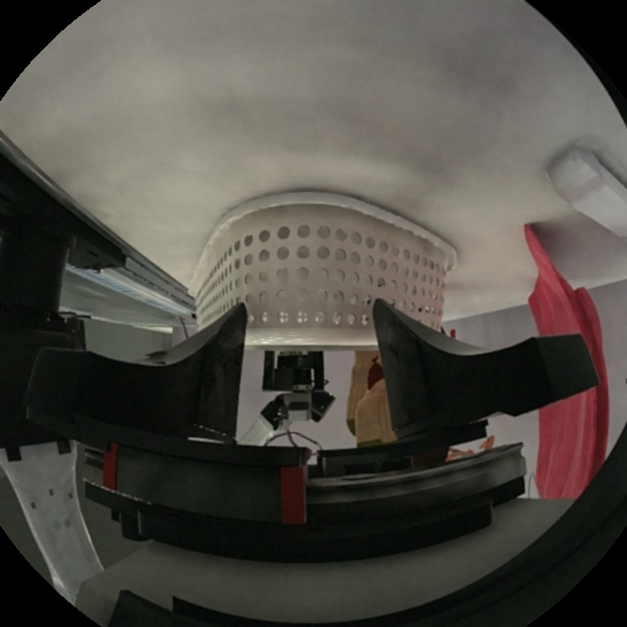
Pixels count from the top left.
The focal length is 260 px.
Q: So how far away from us is the white perforated basket @ 221,239 in this picture? No need to be exact.
A: 8 inches
Q: If you stretched a string from the surface at 422,343 straight to the white perforated basket @ 221,239, how long would it be? No need to be exact.
A: 7 inches
Q: Is the surface at 102,146 more distant from the camera than 7 inches?
A: Nope
Q: What's the difference between how far the surface at 274,307 is and how far the surface at 220,351 is from the camera? No need to be exact.
A: 2 inches
Q: Of the two, the surface at 418,368 and the surface at 74,265, which one is farther back?
A: The surface at 74,265
Q: camera to the surface at 422,343 distance pls
No need to be exact.
A: 3 inches
Q: Guess how far the surface at 269,208 is from the lens. No need to be exact.
A: 6 inches
